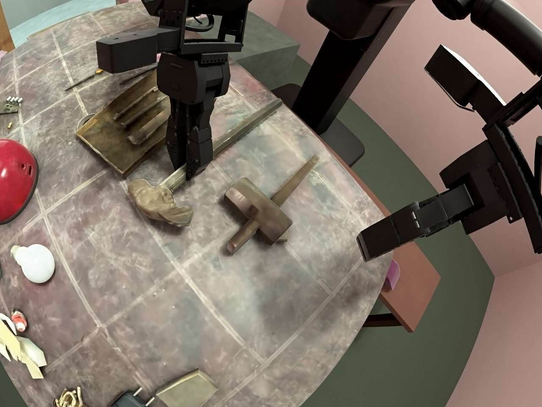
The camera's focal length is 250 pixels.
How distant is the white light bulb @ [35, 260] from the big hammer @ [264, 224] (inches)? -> Approximately 13.5 inches.
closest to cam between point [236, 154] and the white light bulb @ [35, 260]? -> The white light bulb @ [35, 260].
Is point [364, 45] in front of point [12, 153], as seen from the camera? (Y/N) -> N.
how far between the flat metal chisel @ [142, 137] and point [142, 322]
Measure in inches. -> Approximately 12.1 inches.
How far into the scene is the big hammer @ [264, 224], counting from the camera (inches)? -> Approximately 14.3 inches.
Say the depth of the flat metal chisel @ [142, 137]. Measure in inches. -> Approximately 15.7 inches.
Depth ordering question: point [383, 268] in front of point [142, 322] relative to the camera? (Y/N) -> N.
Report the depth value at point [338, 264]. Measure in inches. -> Approximately 16.3 inches.
